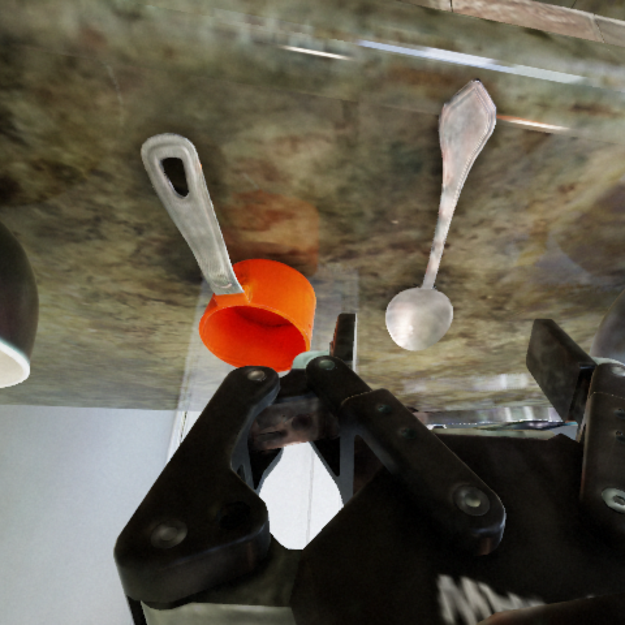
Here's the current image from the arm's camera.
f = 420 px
<question>Is the gripper pointing at the measuring cup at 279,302 tightly enough, meaning within 28 mm?
[A] No
[B] Yes</question>
<answer>A</answer>
<question>Advance the TCP 100 mm along its approach direction: would it remain short of the silver spoon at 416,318?
[A] Yes
[B] No</question>
<answer>B</answer>
<question>Is the surface at 44,182 on the left or right of the gripper as seen in the photo?
[A] left
[B] right</question>
<answer>A</answer>
<question>Is the separation between the surface at 56,281 and the tool tip below 90 mm?
[A] No
[B] Yes</question>
<answer>A</answer>
<question>In a straight line, how far is the surface at 431,195 from the fingertips?
[A] 25 mm
[B] 12 mm
[C] 53 mm</question>
<answer>C</answer>
<question>Along the approach vector, what's the offset from the TCP to the surface at 44,182?</question>
<answer>15 mm.</answer>
<question>Up or down, going by the wrist camera, to point the end effector at the surface at 44,182?
[A] down
[B] up</question>
<answer>B</answer>
